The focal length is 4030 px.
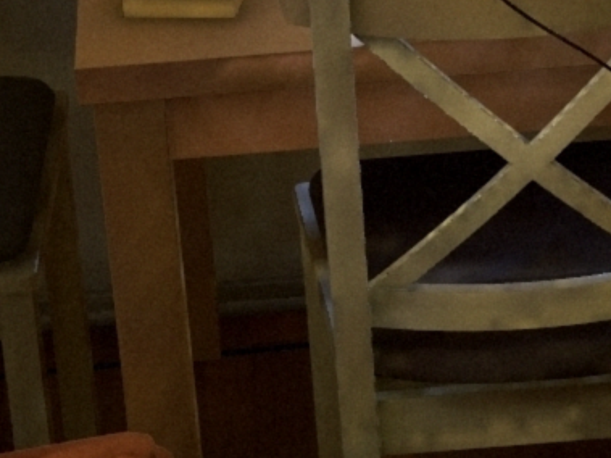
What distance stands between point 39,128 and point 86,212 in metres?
0.59

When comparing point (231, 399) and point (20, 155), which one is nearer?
point (20, 155)

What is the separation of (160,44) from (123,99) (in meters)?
0.06

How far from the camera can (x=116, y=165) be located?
359.2cm

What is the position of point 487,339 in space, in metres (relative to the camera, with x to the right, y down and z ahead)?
(0.162, 0.098, 3.580)

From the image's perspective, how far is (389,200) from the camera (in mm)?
3827

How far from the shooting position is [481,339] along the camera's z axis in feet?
11.75

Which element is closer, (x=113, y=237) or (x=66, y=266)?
(x=113, y=237)

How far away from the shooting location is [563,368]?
3563 mm

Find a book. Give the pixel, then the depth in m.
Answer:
(211,4), 3.602 m

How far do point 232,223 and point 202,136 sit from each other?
1072mm

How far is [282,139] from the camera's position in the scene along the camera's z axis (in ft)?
11.79

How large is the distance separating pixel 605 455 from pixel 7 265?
80.8cm

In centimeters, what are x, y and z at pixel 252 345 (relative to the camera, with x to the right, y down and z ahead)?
(-6.1, 13.4, 462.9)

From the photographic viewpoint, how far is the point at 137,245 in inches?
142.86

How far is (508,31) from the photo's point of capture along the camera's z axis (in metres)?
3.35

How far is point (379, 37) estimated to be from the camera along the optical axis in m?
3.37

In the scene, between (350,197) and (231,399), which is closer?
(350,197)
